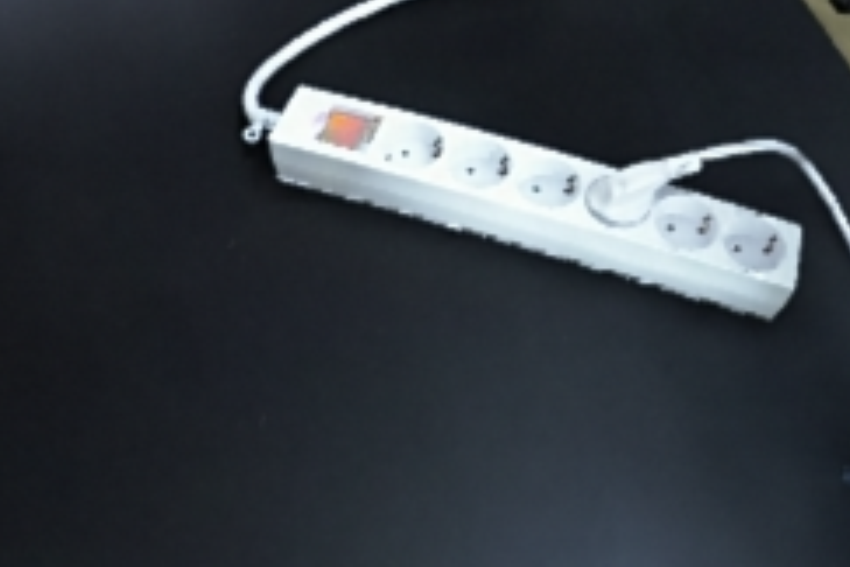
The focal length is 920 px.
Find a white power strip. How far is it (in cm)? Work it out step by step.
Location: (390, 141)
Endpoints: (252, 117), (797, 275)
Apparent span = √((797 − 252)² + (275 − 117)²) = 567 px
True span ≈ 34.8 cm
Distance from the camera = focal length × true span ÷ apparent span = 920 × 34.8 ÷ 567 = 56.5 cm
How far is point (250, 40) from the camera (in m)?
0.63
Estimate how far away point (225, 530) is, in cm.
45.2
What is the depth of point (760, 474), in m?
0.48
